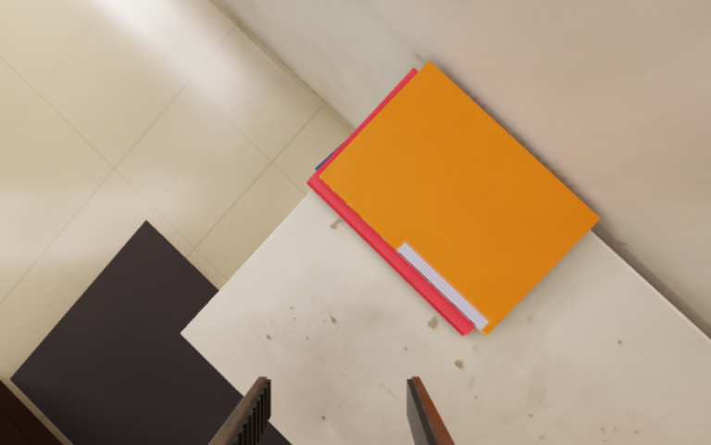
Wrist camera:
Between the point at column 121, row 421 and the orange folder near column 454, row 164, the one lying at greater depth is the point at column 121, row 421.
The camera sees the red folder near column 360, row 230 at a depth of 35.2 cm.
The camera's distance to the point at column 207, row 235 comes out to 114.3 cm.
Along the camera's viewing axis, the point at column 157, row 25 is 113.6 cm out.
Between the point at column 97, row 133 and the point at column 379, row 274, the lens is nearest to the point at column 379, row 274.
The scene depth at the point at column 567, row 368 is 35.4 cm.
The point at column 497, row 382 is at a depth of 36.1 cm.
